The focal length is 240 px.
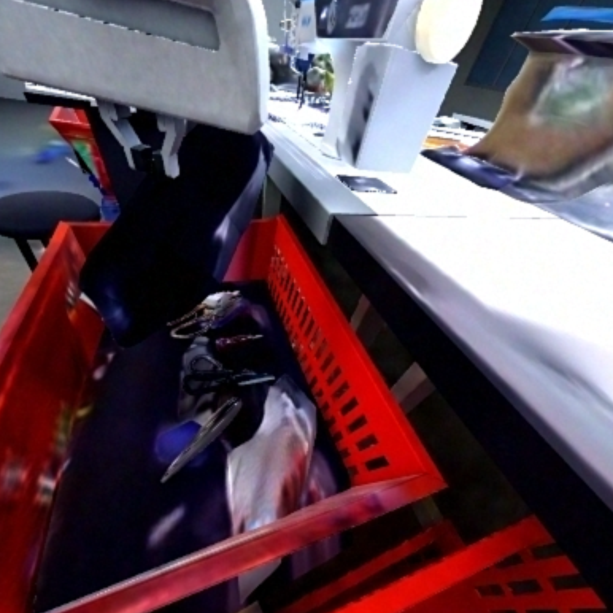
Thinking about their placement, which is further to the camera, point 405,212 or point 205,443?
point 405,212

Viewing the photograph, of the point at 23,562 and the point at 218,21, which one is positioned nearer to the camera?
the point at 218,21

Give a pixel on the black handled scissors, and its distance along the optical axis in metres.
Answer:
(224, 378), 0.417 metres

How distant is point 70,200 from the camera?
2.762 ft

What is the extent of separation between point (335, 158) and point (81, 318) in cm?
57.4

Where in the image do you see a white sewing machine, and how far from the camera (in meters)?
(380, 23), 0.426 meters

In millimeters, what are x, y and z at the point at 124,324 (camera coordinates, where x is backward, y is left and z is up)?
(-275, 214, -30)

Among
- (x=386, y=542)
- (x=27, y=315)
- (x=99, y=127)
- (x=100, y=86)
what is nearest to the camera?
(x=100, y=86)

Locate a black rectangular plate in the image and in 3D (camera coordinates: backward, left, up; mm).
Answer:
(354, 183), at (-421, -72, 174)

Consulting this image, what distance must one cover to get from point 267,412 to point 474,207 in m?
0.487

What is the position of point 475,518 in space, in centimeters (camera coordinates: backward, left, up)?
(-70.0, -54.2, -69.9)

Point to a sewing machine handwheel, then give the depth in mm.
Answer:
(435, 32), 395 mm

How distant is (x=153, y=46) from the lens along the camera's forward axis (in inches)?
7.44

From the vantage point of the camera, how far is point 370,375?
34.7cm

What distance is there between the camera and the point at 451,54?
0.418 m

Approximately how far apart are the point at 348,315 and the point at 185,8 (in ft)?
4.106

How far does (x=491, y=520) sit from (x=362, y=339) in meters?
0.731

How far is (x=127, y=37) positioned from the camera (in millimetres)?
187

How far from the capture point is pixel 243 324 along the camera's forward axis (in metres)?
0.584

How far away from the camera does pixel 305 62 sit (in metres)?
0.802

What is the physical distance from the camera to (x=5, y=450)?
0.224 meters
